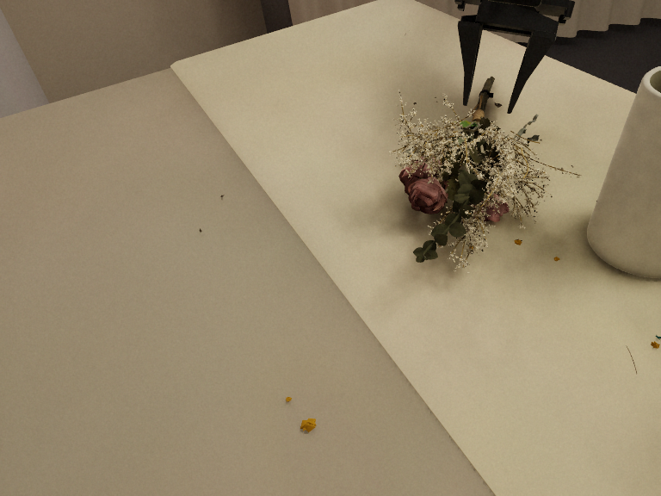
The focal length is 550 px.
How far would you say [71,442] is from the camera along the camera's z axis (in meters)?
0.356

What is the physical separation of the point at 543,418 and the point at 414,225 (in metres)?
0.194

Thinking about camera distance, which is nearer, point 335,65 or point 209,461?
point 209,461

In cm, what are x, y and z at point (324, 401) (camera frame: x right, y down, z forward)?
(-0.4, 9.8, 35.2)

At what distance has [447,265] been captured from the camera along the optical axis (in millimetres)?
425

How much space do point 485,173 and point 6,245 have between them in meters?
0.446

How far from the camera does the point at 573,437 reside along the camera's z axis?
0.311m

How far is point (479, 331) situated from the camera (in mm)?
375

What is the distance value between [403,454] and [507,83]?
0.461 meters

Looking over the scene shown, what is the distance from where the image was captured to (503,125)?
56.3cm

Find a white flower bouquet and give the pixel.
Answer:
(472, 205)

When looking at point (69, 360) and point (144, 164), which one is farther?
point (144, 164)

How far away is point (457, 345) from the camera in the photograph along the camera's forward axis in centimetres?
36.8

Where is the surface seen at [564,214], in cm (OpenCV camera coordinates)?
(19.0, -2.7, 45.0)

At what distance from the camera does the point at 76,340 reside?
1.387ft

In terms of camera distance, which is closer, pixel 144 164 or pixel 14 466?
pixel 14 466

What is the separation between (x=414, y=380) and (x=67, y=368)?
25.0cm

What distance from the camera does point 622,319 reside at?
365 millimetres
